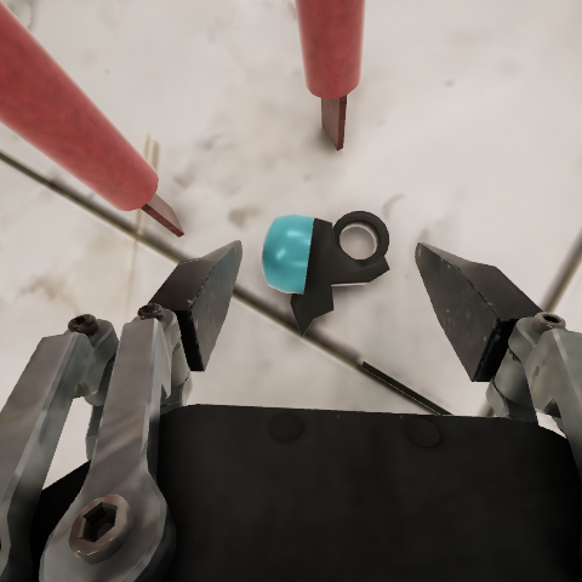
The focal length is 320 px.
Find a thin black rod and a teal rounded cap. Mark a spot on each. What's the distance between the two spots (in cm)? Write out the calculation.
Thin black rod: pixel (378, 375), depth ~ 14.1 cm
Teal rounded cap: pixel (313, 255), depth ~ 13.2 cm
Gap across the image ~ 6.0 cm
Depth gap = 14.1 - 13.2 = 0.9 cm
Straight-line distance = sqrt(gap across the image**2 + depth gap**2) = sqrt(6.0**2 + 0.9**2) = 6.1 cm
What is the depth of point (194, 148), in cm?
15.5
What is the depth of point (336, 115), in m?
0.130
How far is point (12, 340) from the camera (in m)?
0.153
